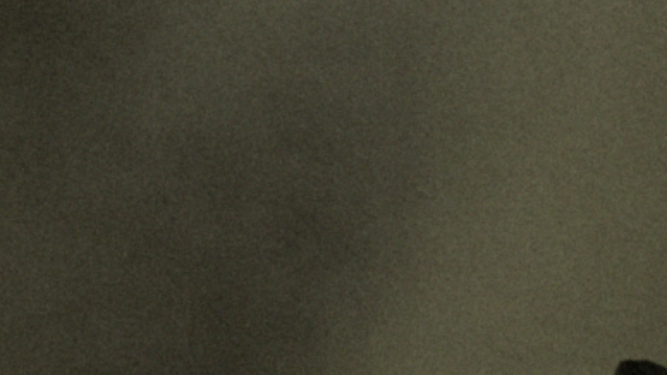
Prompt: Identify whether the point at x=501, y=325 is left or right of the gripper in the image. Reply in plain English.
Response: It's right for the point at x=501, y=325.

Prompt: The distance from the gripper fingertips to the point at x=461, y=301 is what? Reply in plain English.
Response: roughly 136 mm

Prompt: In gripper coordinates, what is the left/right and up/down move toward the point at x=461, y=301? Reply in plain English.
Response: Shift 52 mm right and 68 mm down.

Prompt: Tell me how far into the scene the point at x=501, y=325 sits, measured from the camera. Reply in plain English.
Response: About 224 mm.

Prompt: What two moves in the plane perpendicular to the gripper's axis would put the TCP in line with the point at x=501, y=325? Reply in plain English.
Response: Move the gripper 61 mm right and 74 mm down.

